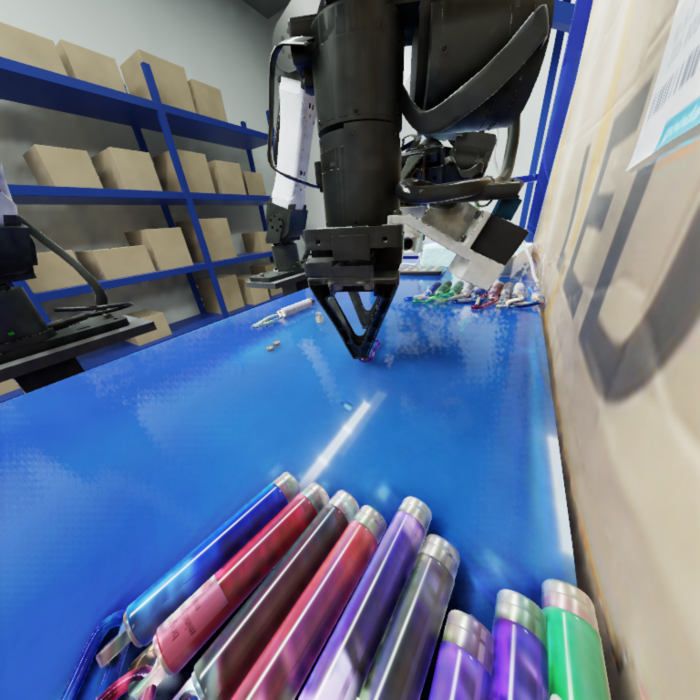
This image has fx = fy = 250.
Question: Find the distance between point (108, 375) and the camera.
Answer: The camera is 24.6 cm from point (108, 375).

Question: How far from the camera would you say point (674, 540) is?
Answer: The camera is 5.4 cm from point (674, 540).

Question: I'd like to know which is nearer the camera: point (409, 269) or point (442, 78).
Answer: Point (442, 78), it seems.

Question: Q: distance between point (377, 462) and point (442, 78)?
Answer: Around 21.1 cm.

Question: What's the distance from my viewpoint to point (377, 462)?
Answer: 13.2 cm.

